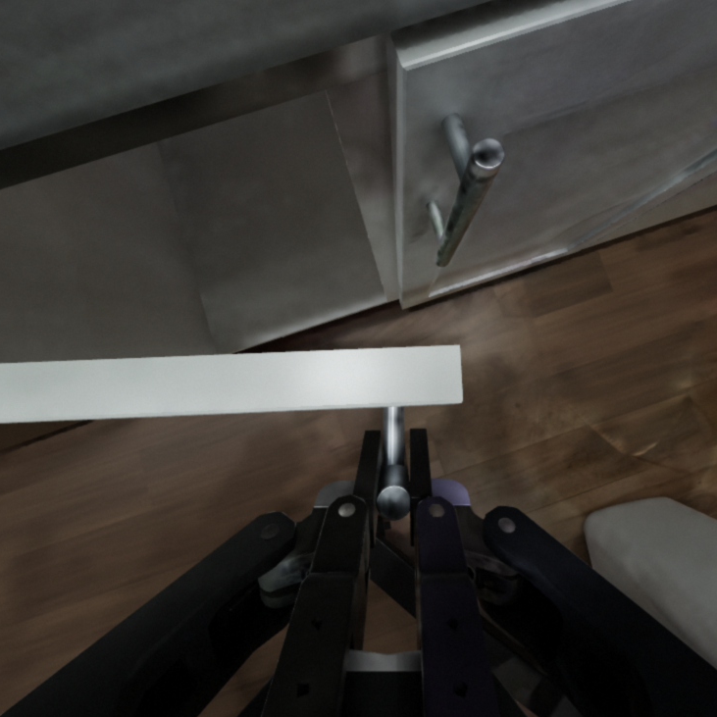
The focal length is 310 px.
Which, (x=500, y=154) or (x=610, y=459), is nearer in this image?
(x=500, y=154)

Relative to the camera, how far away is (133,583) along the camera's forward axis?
0.93 metres

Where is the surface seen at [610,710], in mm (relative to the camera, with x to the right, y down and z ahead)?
(54, 72, 65)

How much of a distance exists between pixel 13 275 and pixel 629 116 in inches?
23.45

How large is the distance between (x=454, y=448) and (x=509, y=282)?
45.0cm

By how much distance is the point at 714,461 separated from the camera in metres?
0.68

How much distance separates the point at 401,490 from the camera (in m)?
0.11

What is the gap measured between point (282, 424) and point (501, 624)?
798 mm

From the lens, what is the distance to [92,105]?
9.9cm

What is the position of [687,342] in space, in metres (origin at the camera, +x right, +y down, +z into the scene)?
(0.863, -0.050, 0.672)

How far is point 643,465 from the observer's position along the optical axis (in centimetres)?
70.5

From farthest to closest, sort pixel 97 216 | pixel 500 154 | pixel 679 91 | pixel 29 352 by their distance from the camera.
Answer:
pixel 97 216, pixel 29 352, pixel 679 91, pixel 500 154

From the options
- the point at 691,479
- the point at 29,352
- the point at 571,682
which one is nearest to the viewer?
the point at 571,682

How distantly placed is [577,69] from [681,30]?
0.149ft

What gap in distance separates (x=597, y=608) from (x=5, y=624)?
4.526ft

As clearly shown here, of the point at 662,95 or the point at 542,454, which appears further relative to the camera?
the point at 542,454

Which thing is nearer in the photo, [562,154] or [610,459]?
[562,154]

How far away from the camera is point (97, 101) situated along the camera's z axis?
9.8cm

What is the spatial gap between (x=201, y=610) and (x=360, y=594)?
3.4 centimetres

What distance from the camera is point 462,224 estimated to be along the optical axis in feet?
0.48

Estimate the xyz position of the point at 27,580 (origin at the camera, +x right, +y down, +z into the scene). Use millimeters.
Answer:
(-766, 513, 971)

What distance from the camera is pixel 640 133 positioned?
0.18m

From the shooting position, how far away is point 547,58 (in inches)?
3.89
